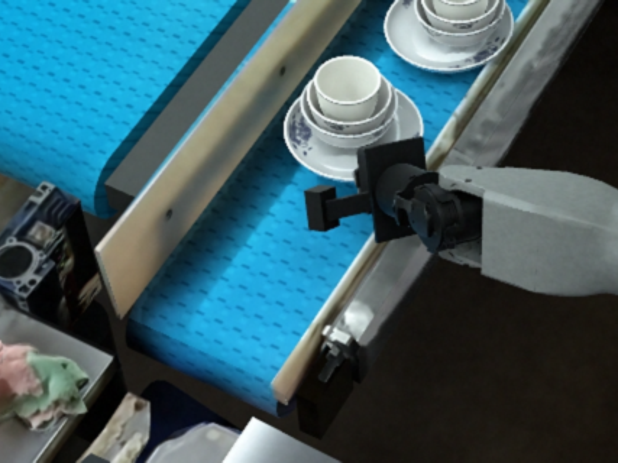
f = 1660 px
- What depth does the camera see the pink-green crumpled cloth @ (x=62, y=382) at?
- Around 1.74 meters.
- What's the difference between how far the surface at (x=233, y=227) is and how far the surface at (x=614, y=265) is from the camera?
- Roughly 0.35 meters.
- Camera distance of the surface at (x=440, y=10)?
- Its depth is about 1.96 meters.
- The surface at (x=300, y=193) is how far from the camera?
- That's 1.89 meters.
